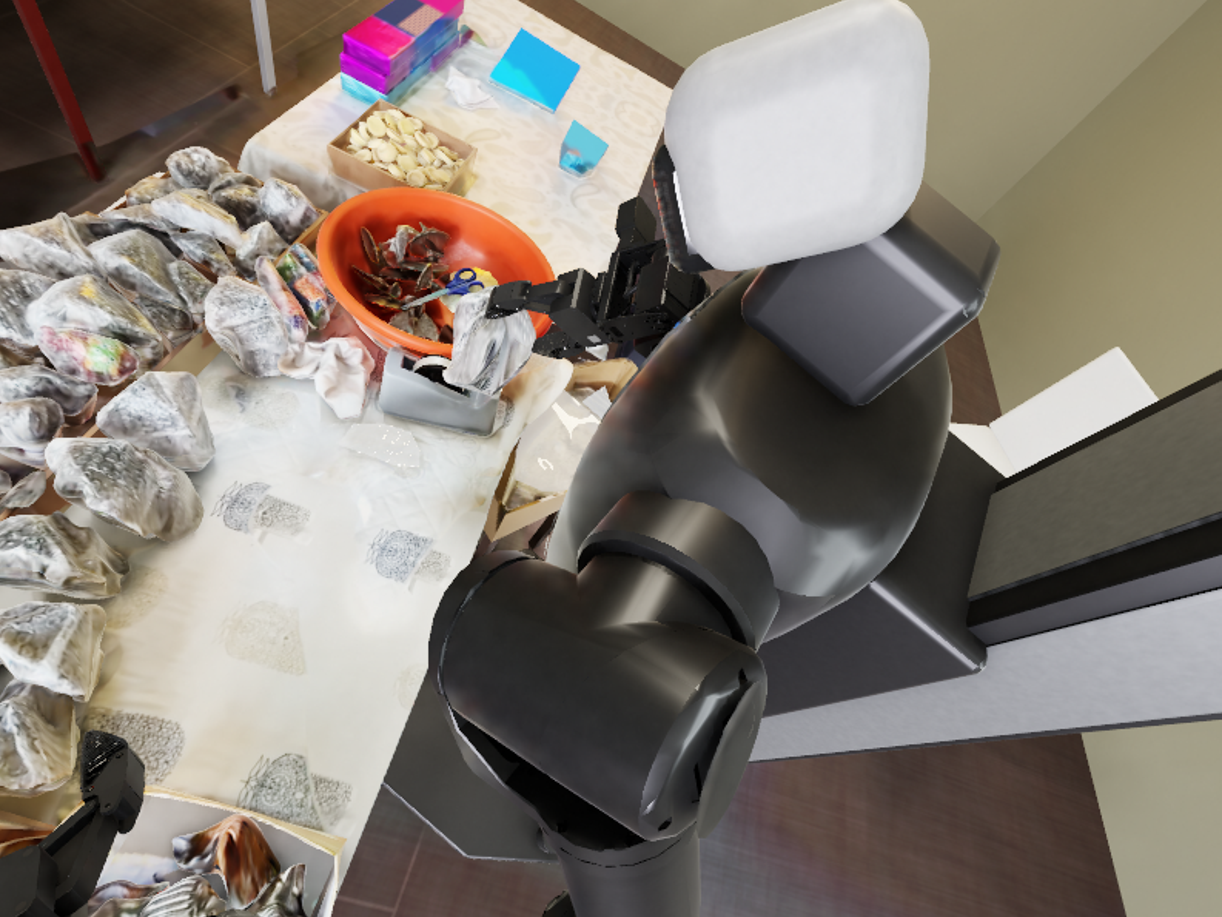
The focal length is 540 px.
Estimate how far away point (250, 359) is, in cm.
82.5
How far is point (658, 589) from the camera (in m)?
0.236
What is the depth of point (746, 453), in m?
0.256
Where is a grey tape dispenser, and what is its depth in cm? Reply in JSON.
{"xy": [416, 398], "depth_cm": 88.1}
